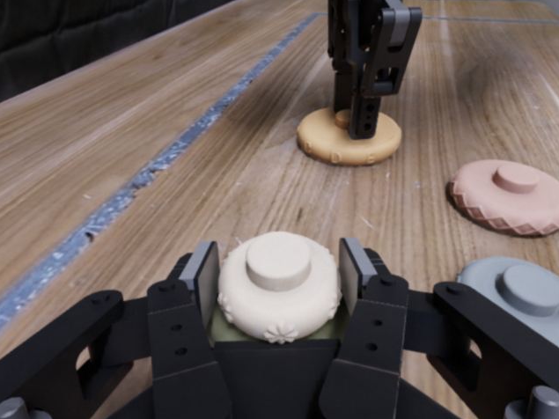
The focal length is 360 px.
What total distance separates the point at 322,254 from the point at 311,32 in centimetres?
61.9

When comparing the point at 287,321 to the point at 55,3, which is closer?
the point at 287,321

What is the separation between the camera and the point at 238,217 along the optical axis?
25.5cm

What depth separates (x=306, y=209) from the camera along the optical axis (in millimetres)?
261

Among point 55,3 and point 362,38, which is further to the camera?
point 55,3

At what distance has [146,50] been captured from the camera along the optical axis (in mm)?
593

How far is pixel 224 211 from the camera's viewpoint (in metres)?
0.260

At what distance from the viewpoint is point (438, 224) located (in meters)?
0.244

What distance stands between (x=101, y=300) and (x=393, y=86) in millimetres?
226

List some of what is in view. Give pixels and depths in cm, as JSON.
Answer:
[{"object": "pink ring", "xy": [493, 202], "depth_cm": 23.5}, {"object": "yellow orange ring", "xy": [334, 146], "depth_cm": 29.7}, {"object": "small cream ring", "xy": [283, 297], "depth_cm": 13.5}]

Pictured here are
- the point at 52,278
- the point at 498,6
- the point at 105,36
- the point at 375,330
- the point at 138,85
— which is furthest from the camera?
the point at 498,6

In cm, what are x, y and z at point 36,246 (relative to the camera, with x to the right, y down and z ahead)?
(-16.1, 2.4, 23.7)

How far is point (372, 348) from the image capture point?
0.251 feet

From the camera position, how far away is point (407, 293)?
0.104 metres

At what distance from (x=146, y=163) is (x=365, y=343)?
283 mm

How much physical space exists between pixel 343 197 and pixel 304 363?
200 mm

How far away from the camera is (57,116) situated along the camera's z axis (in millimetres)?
396

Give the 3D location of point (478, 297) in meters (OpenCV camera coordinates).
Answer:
(0.056, 0.025, 0.101)
